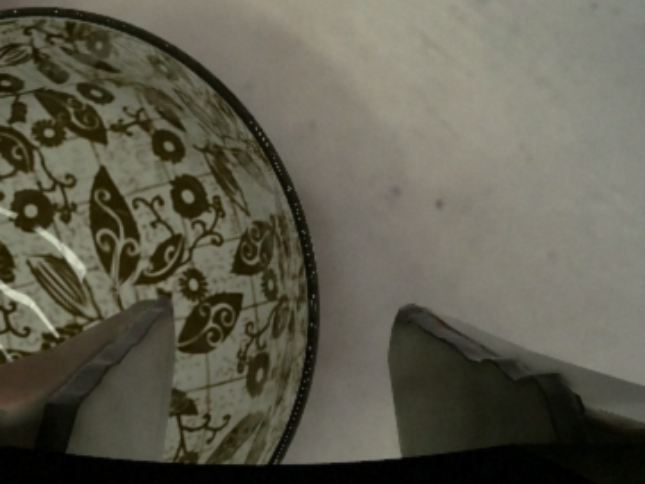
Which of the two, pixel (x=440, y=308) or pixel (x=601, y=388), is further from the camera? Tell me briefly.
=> Between pixel (x=440, y=308) and pixel (x=601, y=388), the more distant from the lens is pixel (x=440, y=308).
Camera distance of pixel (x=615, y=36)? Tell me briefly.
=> Seen from the camera, pixel (x=615, y=36) lies at a depth of 217 millimeters.
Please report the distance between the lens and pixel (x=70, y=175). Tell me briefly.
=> The camera sees pixel (x=70, y=175) at a depth of 227 millimeters.
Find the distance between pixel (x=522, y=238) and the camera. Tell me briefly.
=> The depth of pixel (x=522, y=238) is 221 millimeters.
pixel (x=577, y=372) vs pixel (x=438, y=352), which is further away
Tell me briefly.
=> Measured from the camera, the farther of pixel (x=577, y=372) and pixel (x=438, y=352) is pixel (x=438, y=352).
